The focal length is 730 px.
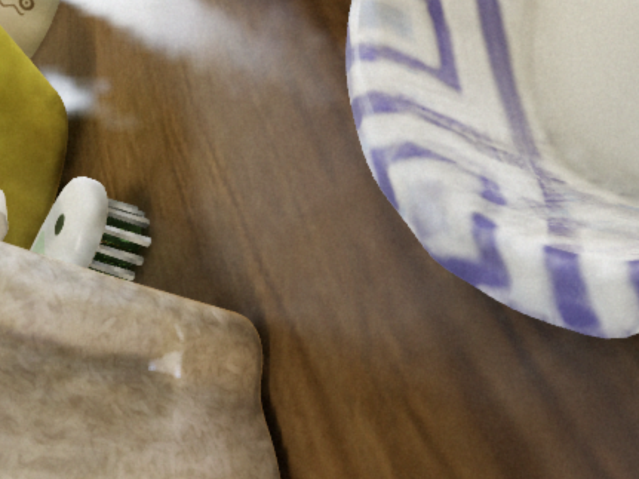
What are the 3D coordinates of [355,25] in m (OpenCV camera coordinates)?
(0.007, -0.044, 0.147)

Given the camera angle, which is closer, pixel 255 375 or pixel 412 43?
pixel 412 43

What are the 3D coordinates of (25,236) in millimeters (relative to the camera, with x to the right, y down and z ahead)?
(-139, -2, 326)

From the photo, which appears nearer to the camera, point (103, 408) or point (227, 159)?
point (103, 408)

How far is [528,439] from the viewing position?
0.130 m

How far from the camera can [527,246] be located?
0.330 feet

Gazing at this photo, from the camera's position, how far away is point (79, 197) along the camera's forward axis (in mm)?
246

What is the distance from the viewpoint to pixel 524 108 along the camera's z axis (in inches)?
5.80

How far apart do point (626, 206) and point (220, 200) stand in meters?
0.139

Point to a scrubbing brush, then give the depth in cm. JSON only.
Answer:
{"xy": [71, 224], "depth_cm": 24.4}

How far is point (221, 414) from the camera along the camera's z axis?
170 millimetres

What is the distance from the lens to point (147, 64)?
31.0 cm

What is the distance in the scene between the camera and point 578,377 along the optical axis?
0.126 m

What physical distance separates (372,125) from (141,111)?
0.187m

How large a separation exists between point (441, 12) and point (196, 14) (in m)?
0.167

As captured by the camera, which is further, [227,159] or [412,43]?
[227,159]

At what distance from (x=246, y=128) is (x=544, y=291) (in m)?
0.151

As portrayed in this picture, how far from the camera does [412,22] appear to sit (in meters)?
0.145
